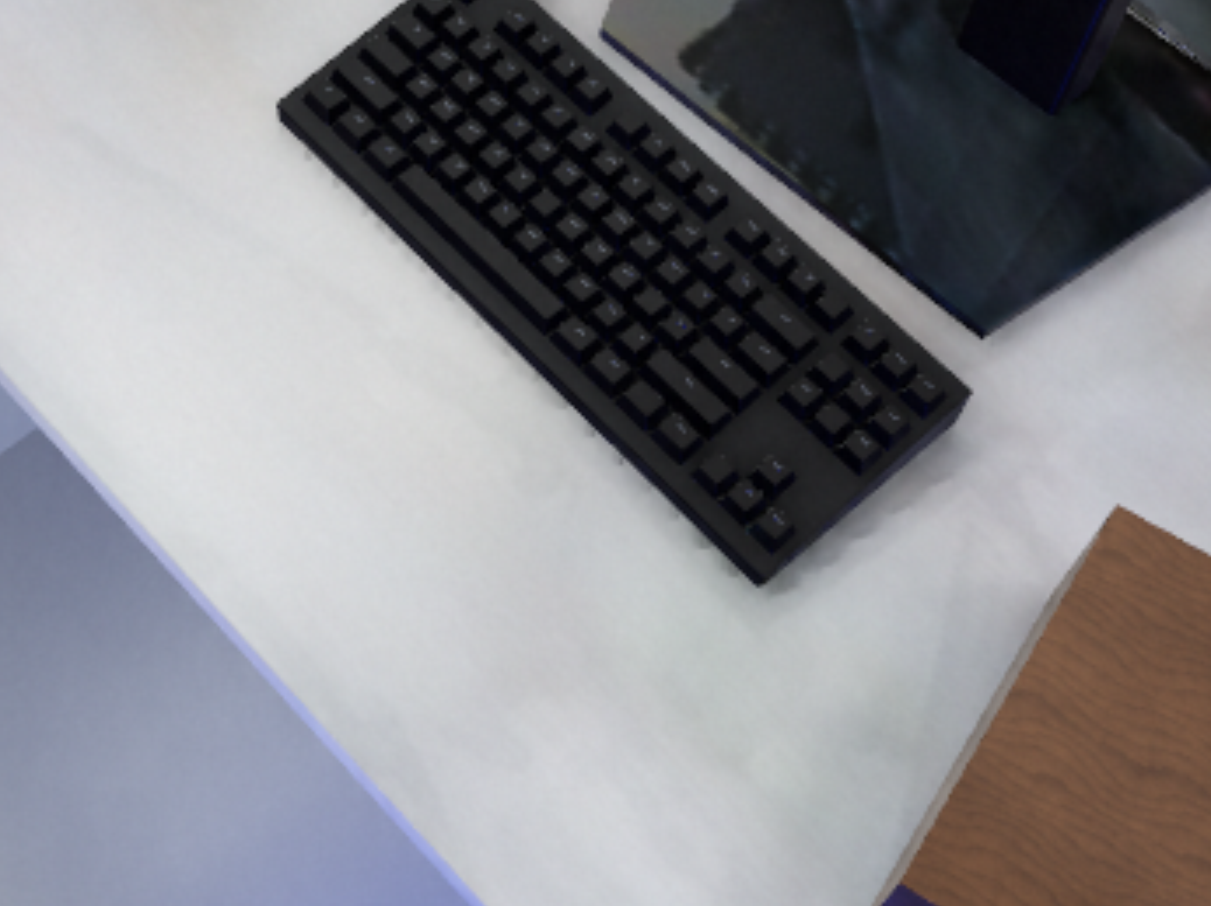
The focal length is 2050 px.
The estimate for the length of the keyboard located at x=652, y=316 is 35.9 centimetres.
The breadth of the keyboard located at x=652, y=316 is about 14.4 centimetres.
